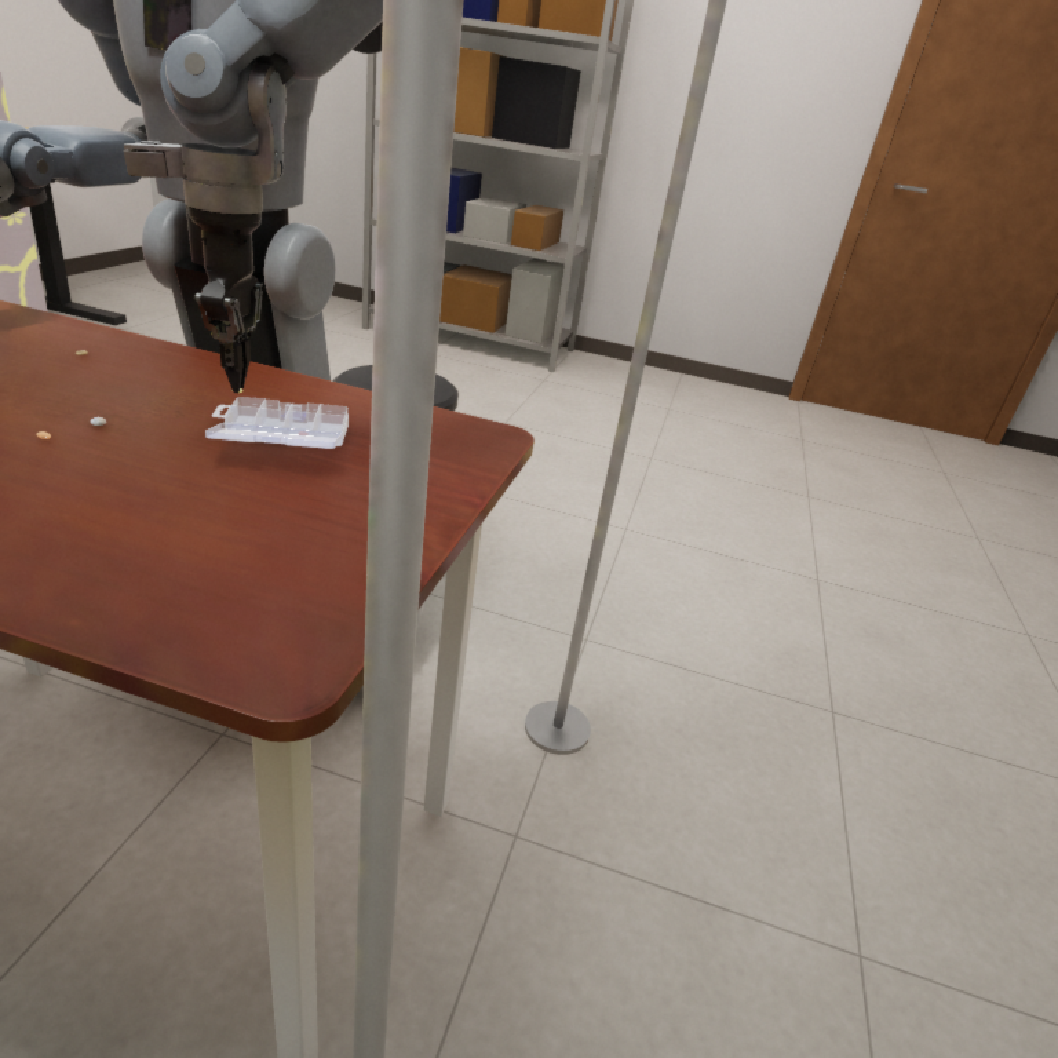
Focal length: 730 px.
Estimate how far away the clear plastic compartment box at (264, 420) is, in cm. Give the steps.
Real size ≈ 15.7 cm
Opposite edges: (212, 416), (346, 428)
Apparent size = √((346 - 212)² + (428 - 416)²) = 135 px
Distance = focal length × real size / apparent size = 730 × 15.7 / 135 = 84.9 cm
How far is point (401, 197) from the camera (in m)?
0.218
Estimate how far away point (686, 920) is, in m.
1.210
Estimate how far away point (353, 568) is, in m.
0.672
